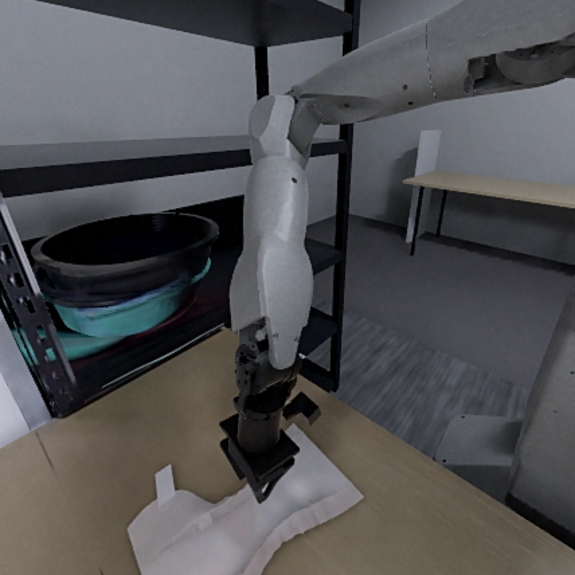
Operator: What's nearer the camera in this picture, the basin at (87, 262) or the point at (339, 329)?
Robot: basin at (87, 262)
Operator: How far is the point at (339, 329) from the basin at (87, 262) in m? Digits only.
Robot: 0.954
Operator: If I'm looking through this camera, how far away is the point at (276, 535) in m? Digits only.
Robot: 0.467
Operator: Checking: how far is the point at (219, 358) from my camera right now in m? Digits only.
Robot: 0.795
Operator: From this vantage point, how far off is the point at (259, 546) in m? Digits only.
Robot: 0.468
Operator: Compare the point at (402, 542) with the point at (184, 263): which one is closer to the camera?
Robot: point at (402, 542)
